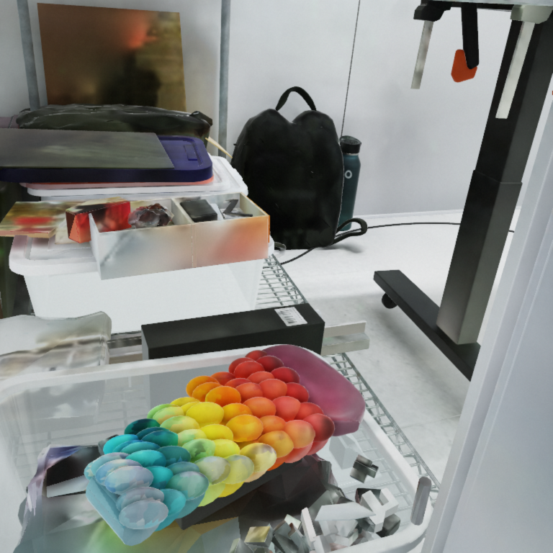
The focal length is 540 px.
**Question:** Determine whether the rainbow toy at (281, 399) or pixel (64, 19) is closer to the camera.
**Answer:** The rainbow toy at (281, 399).

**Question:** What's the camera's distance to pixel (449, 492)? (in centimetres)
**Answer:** ~40.8 centimetres.

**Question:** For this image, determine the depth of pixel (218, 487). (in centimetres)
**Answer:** ~48.5 centimetres.

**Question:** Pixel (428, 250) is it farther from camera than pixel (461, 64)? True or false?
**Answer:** True.

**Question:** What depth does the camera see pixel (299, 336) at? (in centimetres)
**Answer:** ~79.8 centimetres.

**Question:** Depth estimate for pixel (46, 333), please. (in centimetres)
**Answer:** ~82.7 centimetres.

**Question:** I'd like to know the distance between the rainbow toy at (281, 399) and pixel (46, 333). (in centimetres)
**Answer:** ~45.3 centimetres.

